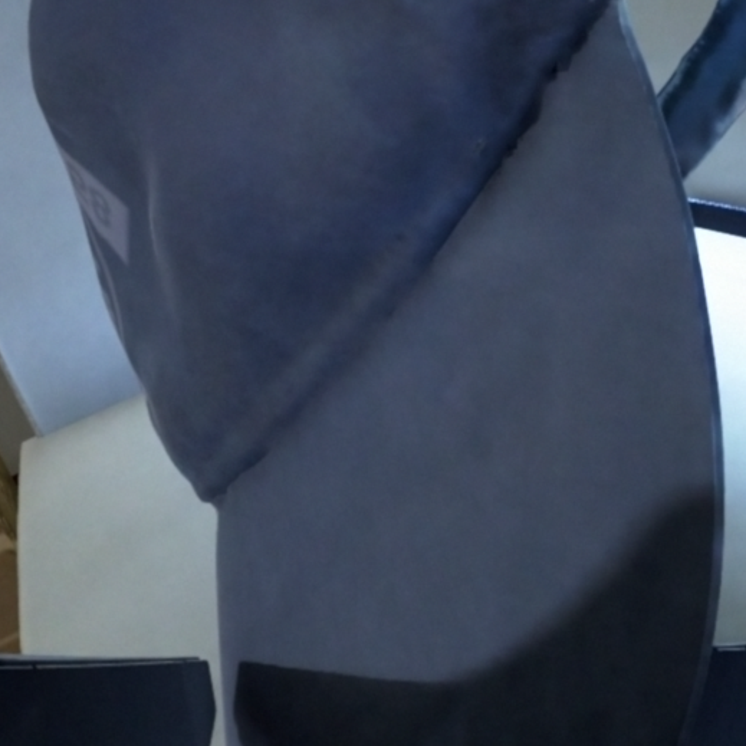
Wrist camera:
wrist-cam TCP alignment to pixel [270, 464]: Left 0.9 in, up 1.2 in
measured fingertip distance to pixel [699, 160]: 5.9 in
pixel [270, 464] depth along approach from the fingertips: 0.5 in
